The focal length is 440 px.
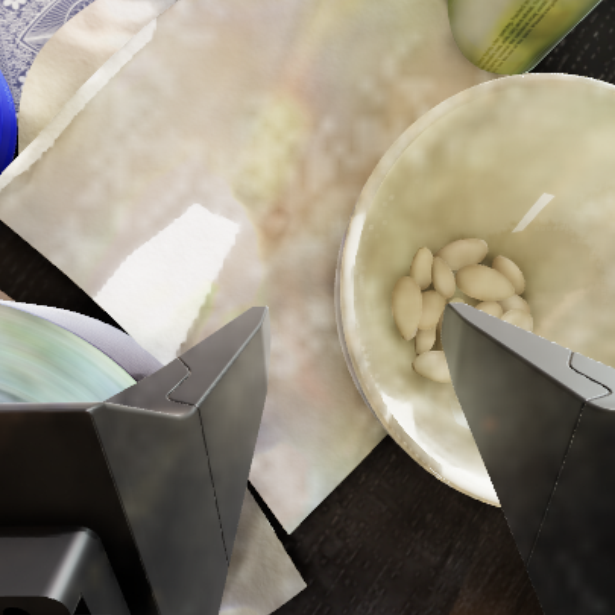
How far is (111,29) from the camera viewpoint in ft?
0.544

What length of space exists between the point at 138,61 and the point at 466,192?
0.126 meters

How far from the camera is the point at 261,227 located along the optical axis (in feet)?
0.558

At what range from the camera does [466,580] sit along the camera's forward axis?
175 millimetres

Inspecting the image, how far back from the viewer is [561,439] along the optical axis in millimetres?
65

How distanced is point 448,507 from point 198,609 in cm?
13.9

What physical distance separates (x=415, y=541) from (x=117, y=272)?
0.155 metres

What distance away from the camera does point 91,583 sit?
43 mm

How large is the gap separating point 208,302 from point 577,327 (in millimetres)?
135

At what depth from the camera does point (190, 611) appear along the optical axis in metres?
0.061

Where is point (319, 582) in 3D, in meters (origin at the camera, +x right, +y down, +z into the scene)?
(0.005, 0.108, 0.169)

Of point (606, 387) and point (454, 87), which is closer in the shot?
point (606, 387)

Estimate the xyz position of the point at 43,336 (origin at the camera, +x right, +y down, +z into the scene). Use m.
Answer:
(-0.071, 0.008, 0.120)

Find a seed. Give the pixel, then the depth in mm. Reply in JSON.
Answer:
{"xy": [466, 254], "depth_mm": 169}

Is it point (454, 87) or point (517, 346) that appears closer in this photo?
point (517, 346)

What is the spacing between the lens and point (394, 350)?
157 mm

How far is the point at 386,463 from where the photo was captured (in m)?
0.175
